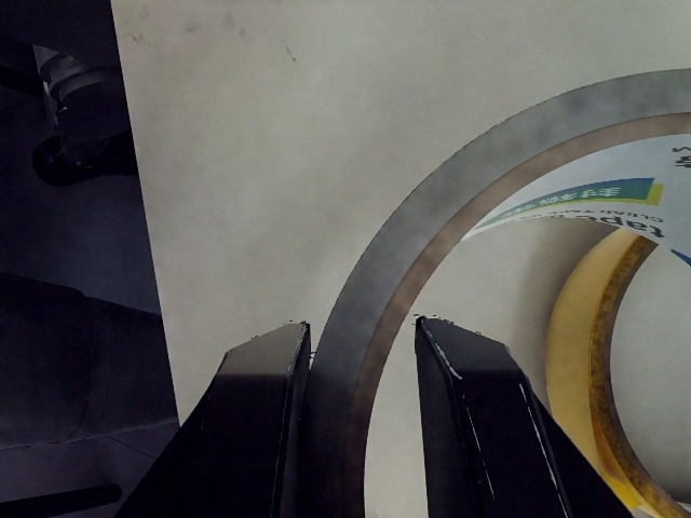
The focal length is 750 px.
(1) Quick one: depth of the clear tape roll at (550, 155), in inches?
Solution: 3.2 inches
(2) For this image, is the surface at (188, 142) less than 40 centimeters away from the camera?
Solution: yes
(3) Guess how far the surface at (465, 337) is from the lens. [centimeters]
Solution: 8.7 centimeters
